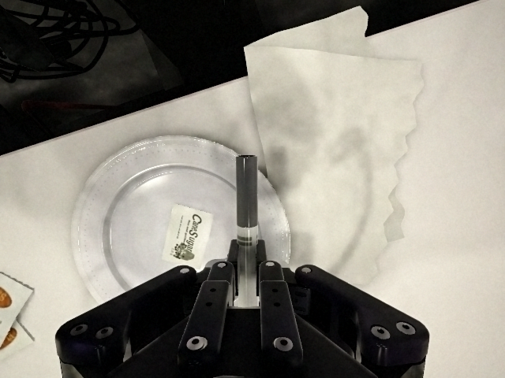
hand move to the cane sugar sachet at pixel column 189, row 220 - Left 2 inches; up 0 inches; forward 2 inches.
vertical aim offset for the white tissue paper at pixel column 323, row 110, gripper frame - Up 4 inches.
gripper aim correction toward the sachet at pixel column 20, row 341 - Left 9 inches; down 4 inches.
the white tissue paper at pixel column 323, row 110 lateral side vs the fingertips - Right.
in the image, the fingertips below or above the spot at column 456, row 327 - Above.
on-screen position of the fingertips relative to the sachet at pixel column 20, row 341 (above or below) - Above.
